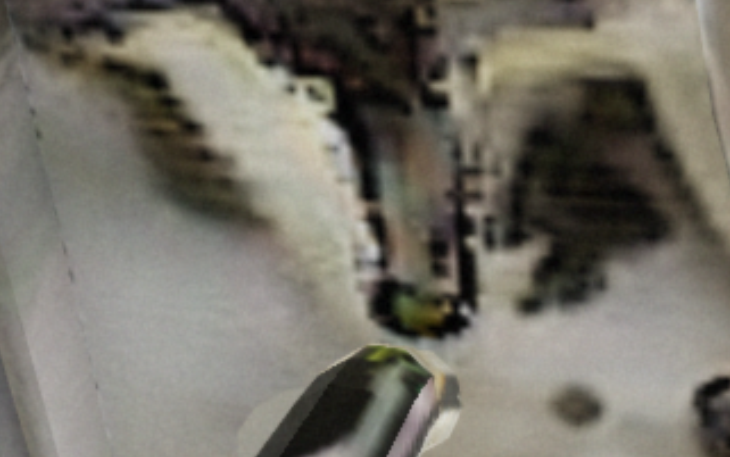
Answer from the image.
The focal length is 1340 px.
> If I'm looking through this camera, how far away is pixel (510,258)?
Pixel (510,258) lies at roughly 111 mm from the camera.
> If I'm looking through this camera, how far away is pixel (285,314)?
Pixel (285,314) lies at roughly 120 mm from the camera.
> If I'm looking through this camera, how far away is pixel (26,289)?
Pixel (26,289) lies at roughly 115 mm from the camera.
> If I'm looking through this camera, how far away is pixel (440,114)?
Pixel (440,114) lies at roughly 104 mm from the camera.
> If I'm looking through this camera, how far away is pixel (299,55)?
Pixel (299,55) lies at roughly 103 mm from the camera.
